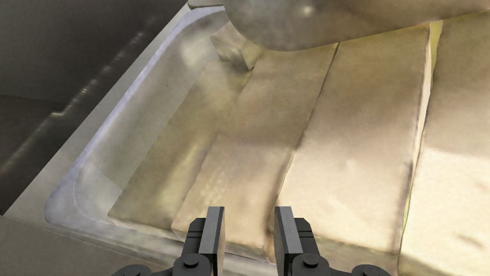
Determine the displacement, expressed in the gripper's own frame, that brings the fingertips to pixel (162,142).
7.6 cm to the left, 2.8 cm down, 19.2 cm forward.
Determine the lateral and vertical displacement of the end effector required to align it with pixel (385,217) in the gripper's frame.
7.9 cm to the right, 2.4 cm down.
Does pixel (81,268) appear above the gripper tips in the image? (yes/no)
No.
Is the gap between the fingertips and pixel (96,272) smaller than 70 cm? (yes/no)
Yes.
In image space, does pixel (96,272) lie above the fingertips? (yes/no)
No.
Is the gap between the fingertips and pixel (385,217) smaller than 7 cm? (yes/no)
No.
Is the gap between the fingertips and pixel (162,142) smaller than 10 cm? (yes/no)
No.
